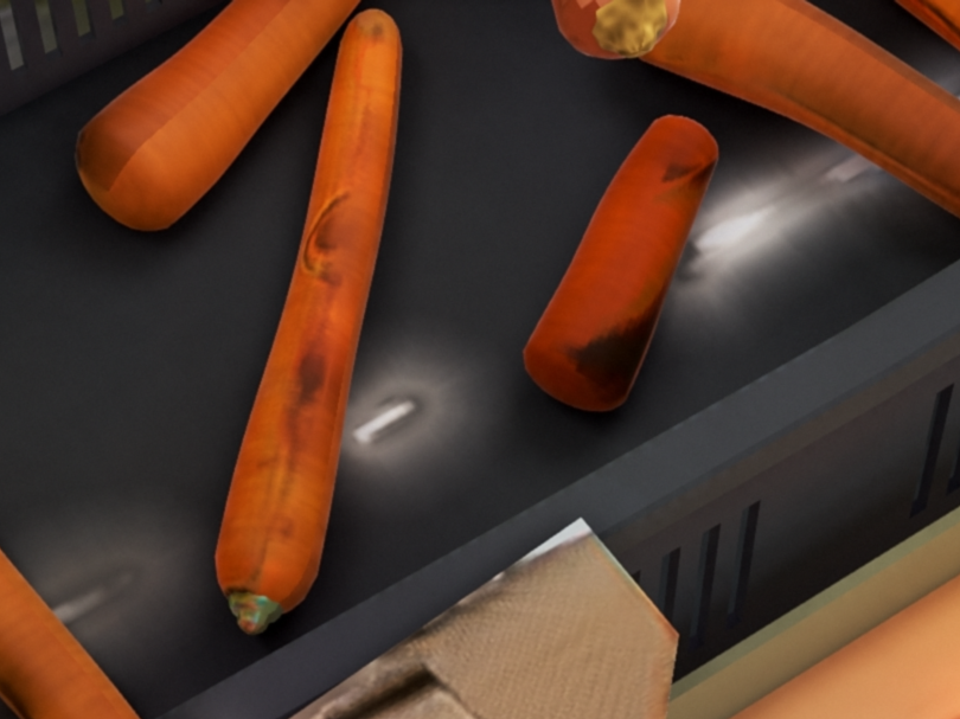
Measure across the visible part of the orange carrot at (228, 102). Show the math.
Actual span ≈ 3.8 cm
Edge pixels: (178, 52), (256, 130)
Span in pixels = √((256 − 178)² + (130 − 52)²) = 110 px
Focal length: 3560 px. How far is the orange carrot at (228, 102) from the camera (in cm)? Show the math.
Depth = focal length × actual span ÷ span in pixels = 3560 × 3.8 ÷ 110 = 123.0 cm
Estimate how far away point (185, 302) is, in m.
1.22
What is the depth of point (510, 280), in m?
1.22
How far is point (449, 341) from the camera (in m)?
1.21
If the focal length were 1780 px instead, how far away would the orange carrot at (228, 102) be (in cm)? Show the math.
Depth = focal length × actual span ÷ span in pixels = 1780 × 3.8 ÷ 110 = 61.5 cm
